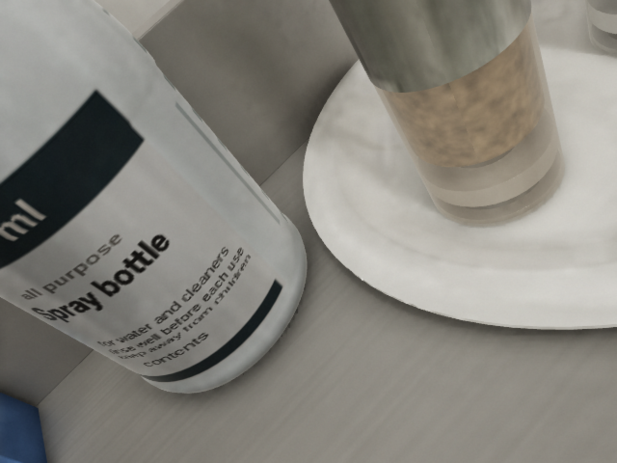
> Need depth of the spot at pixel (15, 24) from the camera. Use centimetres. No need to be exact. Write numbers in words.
twelve centimetres
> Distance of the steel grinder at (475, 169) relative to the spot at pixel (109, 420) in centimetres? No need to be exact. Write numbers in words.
nineteen centimetres
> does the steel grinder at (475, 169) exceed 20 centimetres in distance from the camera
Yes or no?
no
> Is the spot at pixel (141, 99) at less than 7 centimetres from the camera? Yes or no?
no
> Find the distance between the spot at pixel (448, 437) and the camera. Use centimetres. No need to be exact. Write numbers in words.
fourteen centimetres
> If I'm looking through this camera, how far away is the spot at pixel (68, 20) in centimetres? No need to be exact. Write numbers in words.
thirteen centimetres
